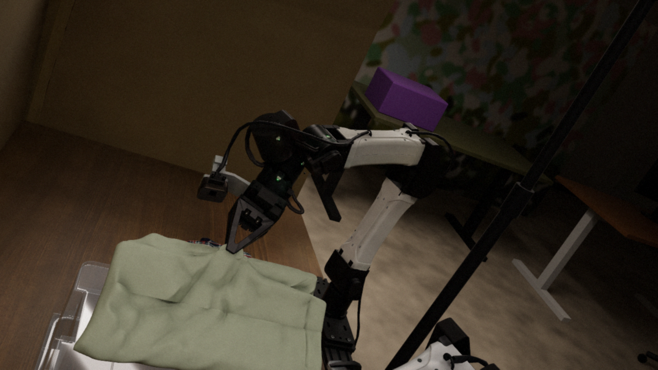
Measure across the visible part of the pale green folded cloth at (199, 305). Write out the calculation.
Physical size ≈ 33.2 cm
Opposite edges: (100, 293), (323, 320)
Size in pixels = sqrt((323 - 100)^2 + (320 - 293)^2) = 225 px
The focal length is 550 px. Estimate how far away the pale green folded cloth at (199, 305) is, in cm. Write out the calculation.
Depth = focal length * physical size / size in pixels = 550 * 33.2 / 225 = 81.2 cm
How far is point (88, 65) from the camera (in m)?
1.419
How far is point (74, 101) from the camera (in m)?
1.454
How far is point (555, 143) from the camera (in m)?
0.839
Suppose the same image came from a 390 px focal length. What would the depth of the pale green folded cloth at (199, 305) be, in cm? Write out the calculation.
Depth = focal length * physical size / size in pixels = 390 * 33.2 / 225 = 57.5 cm
